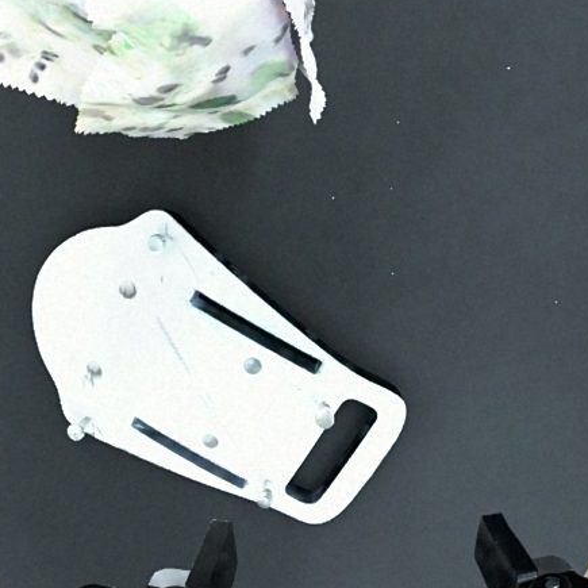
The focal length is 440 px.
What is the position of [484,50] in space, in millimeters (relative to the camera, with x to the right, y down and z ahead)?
(133, -168, 256)

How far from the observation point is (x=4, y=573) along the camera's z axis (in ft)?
1.333

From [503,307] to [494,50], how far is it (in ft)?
0.609

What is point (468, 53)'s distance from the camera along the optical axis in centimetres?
25.8

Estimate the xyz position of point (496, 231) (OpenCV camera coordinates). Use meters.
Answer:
(0.140, -0.040, 0.280)

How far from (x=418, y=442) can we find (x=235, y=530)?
17.3cm

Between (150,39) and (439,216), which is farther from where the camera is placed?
(439,216)

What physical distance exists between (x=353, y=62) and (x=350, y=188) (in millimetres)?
87

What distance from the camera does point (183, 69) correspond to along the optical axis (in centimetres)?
9.2

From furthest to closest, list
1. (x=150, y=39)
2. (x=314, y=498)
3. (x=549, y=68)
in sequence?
(x=314, y=498), (x=549, y=68), (x=150, y=39)

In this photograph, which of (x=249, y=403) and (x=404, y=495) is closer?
(x=249, y=403)

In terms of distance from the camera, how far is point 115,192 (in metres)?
0.299

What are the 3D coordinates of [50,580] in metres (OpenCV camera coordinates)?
(-0.286, 0.345, 0.394)

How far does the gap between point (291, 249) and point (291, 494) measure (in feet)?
0.602

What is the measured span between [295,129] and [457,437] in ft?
0.838

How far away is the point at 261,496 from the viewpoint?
0.286 m

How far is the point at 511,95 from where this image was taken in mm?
260

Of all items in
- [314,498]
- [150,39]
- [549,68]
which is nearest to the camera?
[150,39]

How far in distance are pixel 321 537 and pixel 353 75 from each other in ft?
1.189

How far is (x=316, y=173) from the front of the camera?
0.284m

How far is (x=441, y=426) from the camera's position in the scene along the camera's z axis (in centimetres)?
31.1

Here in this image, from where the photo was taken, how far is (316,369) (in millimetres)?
293

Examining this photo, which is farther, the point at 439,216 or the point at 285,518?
the point at 285,518
